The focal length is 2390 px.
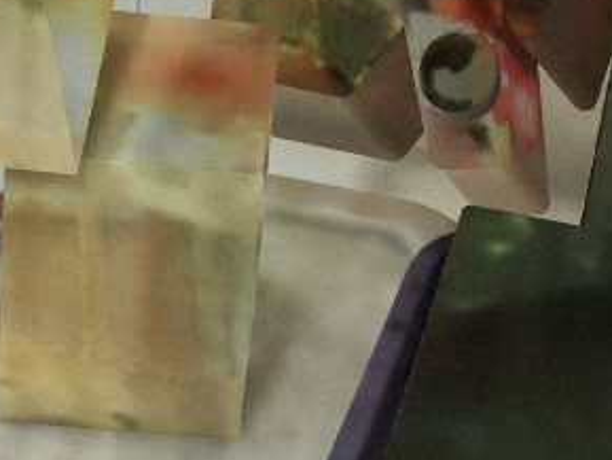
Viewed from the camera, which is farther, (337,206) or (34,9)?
(337,206)

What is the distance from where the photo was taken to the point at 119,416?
3.056 feet

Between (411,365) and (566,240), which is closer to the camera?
(411,365)

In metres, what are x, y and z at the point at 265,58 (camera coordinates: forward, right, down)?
(0.965, -0.016, -0.069)

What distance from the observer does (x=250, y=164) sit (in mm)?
887

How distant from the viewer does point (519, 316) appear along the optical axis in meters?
0.949

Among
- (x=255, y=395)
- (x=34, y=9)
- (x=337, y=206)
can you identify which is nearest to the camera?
(x=34, y=9)

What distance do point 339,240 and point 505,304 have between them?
0.470ft

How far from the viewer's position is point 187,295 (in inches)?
35.65

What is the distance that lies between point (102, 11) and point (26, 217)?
0.082 m

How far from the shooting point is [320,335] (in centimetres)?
101.2

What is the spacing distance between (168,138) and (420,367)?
0.130m

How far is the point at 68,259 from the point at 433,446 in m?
0.154

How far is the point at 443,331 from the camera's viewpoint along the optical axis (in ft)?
3.064

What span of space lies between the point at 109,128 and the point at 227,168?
5.1 cm

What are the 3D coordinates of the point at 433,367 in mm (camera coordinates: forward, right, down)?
(911, 48, 52)

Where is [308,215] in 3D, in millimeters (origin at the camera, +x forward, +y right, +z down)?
(1090, 1, -7)

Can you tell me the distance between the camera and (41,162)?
864mm

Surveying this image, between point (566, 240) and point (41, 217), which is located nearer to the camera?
point (41, 217)

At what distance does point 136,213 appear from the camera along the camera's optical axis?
0.888 meters

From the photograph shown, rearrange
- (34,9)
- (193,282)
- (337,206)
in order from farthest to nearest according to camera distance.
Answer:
(337,206) > (193,282) > (34,9)

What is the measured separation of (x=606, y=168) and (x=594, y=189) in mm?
13

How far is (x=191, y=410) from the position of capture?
3.052 ft
